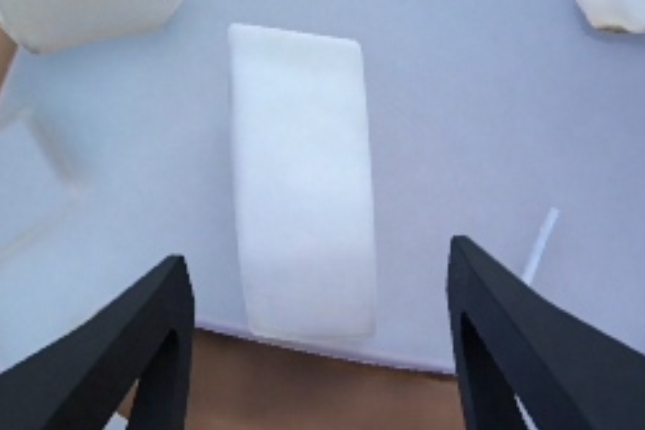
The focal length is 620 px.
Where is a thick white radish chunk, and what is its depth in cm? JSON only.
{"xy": [310, 165], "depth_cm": 9.9}
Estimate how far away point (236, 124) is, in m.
0.101
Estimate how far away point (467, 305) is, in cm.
10.0
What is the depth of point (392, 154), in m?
0.160
